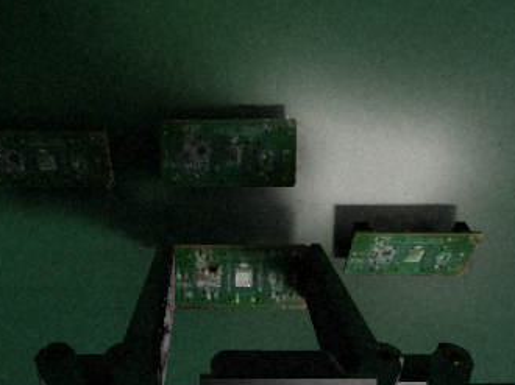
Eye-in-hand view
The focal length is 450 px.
Side to side, the width of the green circuit board located at column 216, row 284 is about 1.1 inches.
The span of the green circuit board located at column 216, row 284 along its longest direction is 2.2 inches.
